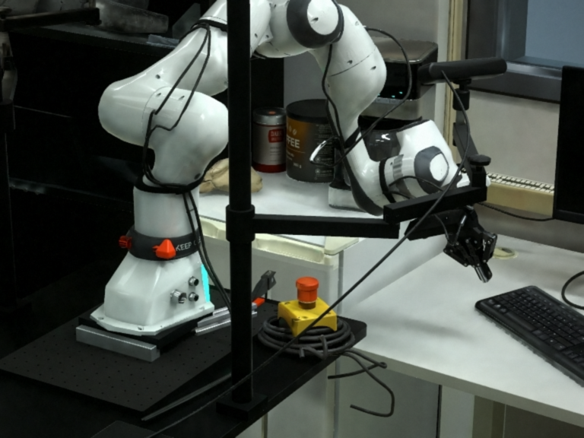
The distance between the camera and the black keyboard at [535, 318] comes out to 2.99 metres.
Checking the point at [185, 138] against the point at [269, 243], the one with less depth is the point at [185, 138].
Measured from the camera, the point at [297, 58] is 3.62 metres away.
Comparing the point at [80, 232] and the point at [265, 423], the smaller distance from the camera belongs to the point at [265, 423].
